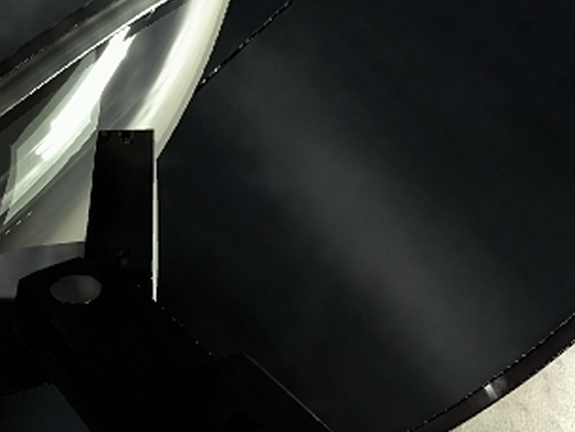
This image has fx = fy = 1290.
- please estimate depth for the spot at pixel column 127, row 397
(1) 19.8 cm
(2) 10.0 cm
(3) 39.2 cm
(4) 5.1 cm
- (2) 10.0 cm
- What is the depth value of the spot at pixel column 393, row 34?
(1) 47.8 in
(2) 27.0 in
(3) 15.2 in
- (3) 15.2 in
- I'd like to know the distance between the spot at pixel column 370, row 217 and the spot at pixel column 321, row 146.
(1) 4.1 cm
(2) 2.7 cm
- (2) 2.7 cm
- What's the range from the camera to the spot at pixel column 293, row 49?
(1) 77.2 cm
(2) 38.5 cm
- (2) 38.5 cm
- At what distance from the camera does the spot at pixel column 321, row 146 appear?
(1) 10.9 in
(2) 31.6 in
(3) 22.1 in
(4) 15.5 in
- (4) 15.5 in
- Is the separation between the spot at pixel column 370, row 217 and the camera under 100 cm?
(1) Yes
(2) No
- (1) Yes
